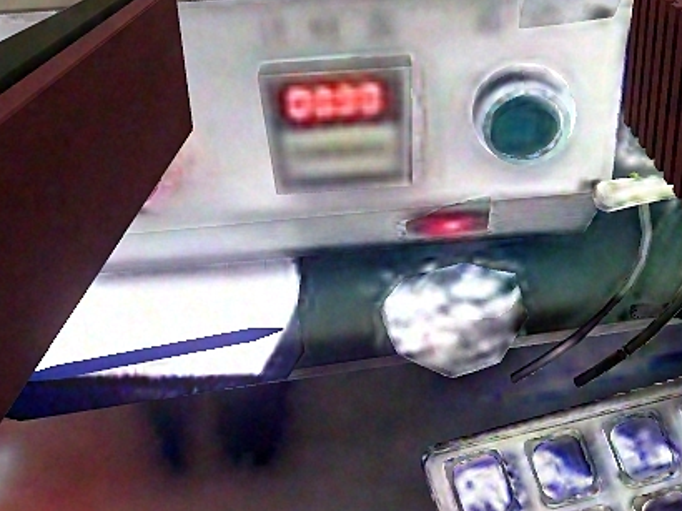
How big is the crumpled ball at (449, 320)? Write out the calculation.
True size ≈ 5.9 cm
Edges: (391, 338), (522, 299)
Apparent size = √((522 − 391)² + (338 − 299)²) = 137 px
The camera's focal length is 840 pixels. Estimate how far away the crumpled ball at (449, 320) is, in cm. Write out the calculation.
Depth = focal length × true size / apparent size = 840 × 5.9 / 137 = 36.2 cm
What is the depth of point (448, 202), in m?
0.32
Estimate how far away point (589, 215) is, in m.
0.35
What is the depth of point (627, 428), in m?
0.67
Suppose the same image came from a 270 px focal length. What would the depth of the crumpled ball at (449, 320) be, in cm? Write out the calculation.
Depth = focal length × true size / apparent size = 270 × 5.9 / 137 = 11.6 cm
